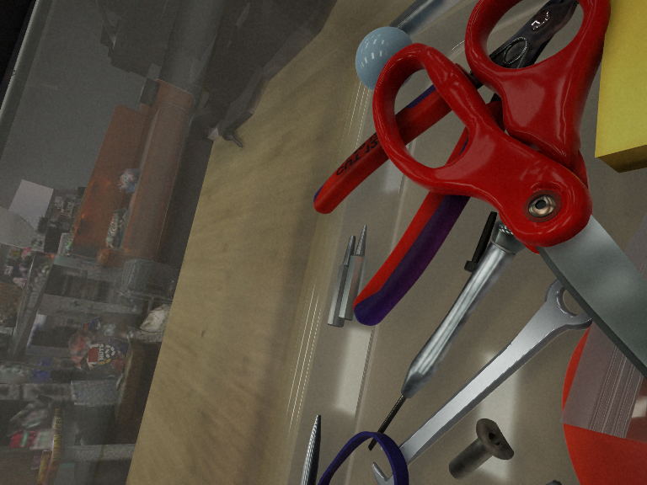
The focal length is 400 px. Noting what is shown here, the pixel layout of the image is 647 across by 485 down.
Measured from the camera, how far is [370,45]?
162mm

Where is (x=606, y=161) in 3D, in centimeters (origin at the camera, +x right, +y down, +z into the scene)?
(6.6, -1.9, 9.2)

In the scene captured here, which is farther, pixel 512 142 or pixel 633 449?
pixel 512 142

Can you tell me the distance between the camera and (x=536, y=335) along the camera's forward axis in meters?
0.101

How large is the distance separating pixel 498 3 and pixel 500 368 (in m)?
0.113

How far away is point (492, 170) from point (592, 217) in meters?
0.026

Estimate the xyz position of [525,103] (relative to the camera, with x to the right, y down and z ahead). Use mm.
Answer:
(53, -36, 103)

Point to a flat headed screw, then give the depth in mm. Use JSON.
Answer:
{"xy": [491, 437], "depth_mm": 103}

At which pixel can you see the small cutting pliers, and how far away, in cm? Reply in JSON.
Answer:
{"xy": [418, 232], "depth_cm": 13.0}

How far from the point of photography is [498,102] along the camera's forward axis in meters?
0.122

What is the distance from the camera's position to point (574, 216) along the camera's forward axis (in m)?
0.085

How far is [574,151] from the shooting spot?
0.306 feet

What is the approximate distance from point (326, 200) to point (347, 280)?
0.137ft

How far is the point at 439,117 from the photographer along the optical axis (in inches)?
5.81

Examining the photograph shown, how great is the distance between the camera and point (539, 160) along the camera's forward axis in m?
0.095

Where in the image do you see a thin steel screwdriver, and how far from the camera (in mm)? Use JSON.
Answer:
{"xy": [495, 255], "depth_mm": 110}

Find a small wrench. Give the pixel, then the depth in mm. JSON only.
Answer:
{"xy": [554, 317], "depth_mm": 98}

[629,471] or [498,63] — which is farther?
[498,63]

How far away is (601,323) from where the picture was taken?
0.079 m

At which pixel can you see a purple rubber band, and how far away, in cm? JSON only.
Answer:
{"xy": [391, 454], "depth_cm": 12.2}

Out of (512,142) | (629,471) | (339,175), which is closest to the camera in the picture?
(629,471)

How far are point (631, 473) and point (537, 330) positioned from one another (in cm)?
3.5
